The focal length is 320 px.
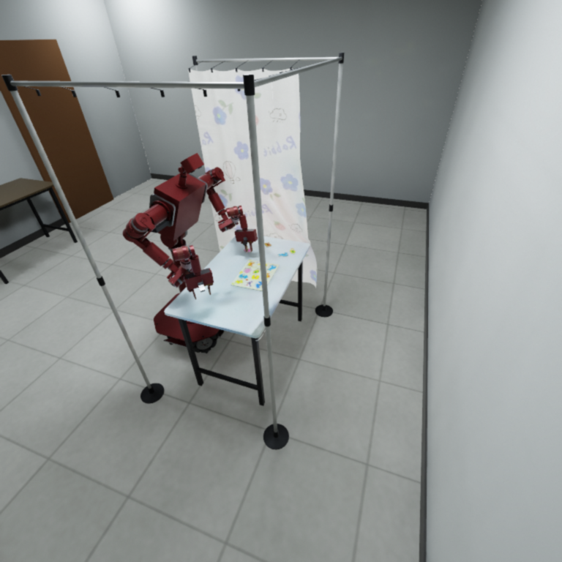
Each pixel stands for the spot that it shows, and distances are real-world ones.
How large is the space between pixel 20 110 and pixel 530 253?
1831mm

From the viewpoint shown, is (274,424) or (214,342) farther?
(214,342)

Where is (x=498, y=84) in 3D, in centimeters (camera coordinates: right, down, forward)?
(124.4, -112.3, 184.1)

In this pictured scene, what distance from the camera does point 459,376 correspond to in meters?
1.495

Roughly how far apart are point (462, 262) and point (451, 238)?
21.47 inches

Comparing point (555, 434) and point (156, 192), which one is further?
point (156, 192)

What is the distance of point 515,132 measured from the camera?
1380mm

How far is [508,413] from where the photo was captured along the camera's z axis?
37.19 inches

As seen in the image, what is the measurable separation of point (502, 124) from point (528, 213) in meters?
0.814

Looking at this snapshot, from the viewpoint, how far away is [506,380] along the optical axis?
1002 mm

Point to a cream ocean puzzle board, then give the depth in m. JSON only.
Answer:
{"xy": [248, 269], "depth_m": 2.152}

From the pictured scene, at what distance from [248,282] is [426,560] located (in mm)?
1617

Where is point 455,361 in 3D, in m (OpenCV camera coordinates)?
(0.870, 0.400, 1.606)

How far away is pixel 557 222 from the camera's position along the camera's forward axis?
88.0cm

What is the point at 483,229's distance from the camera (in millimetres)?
1575

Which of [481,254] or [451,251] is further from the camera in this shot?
[451,251]

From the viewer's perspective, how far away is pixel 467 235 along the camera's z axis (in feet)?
6.114

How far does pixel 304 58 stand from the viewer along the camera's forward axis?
1.828m
